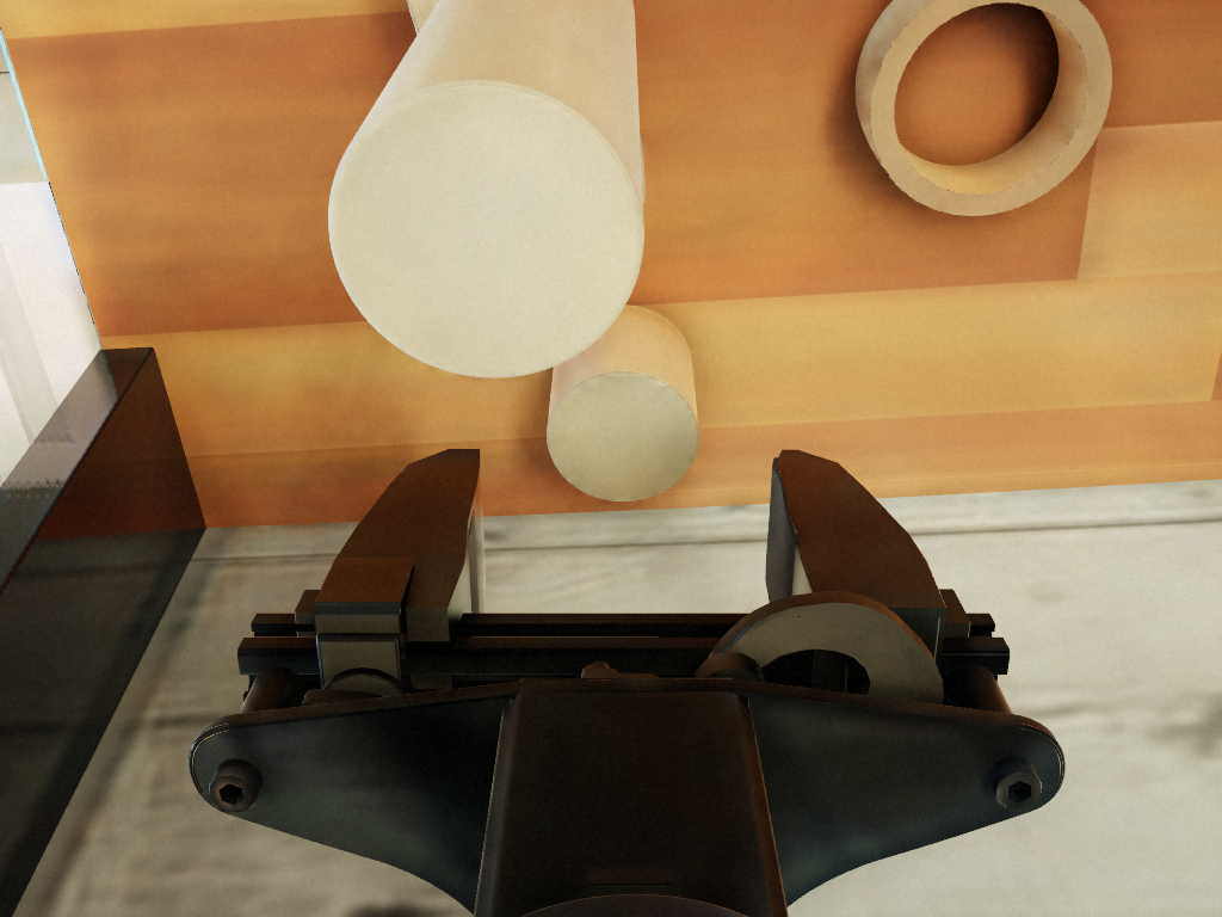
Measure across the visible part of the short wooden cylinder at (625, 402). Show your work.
Physical size ≈ 2.7 cm
Edge pixels: (550, 402), (695, 402)
Size in the image = 695 − 550 = 145 px
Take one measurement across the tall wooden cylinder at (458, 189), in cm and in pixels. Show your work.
Physical size ≈ 2.8 cm
Edge pixels: (331, 189), (641, 189)
Size in the image = 641 − 331 = 310 px
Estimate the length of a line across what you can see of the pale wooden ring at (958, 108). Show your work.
Physical size ≈ 4.2 cm
Edge pixels: (856, 108), (1108, 108)
Size in the image = 1108 − 856 = 252 px
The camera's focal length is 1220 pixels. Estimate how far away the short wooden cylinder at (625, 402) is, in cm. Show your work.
Depth = focal length × physical size ÷ size in the image = 1220 × 2.7 ÷ 145 = 22.7 cm
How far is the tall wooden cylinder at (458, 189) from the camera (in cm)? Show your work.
Depth = focal length × physical size ÷ size in the image = 1220 × 2.8 ÷ 310 = 11.0 cm
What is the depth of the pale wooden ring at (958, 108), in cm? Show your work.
Depth = focal length × physical size ÷ size in the image = 1220 × 4.2 ÷ 252 = 20.3 cm
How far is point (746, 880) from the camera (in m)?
0.11
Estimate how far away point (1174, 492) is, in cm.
26.5
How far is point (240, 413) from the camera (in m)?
0.26
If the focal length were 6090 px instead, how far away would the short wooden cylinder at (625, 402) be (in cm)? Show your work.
Depth = focal length × physical size ÷ size in the image = 6090 × 2.7 ÷ 145 = 113.4 cm
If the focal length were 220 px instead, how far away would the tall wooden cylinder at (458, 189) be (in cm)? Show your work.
Depth = focal length × physical size ÷ size in the image = 220 × 2.8 ÷ 310 = 2.0 cm
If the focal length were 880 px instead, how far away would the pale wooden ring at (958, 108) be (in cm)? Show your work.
Depth = focal length × physical size ÷ size in the image = 880 × 4.2 ÷ 252 = 14.7 cm
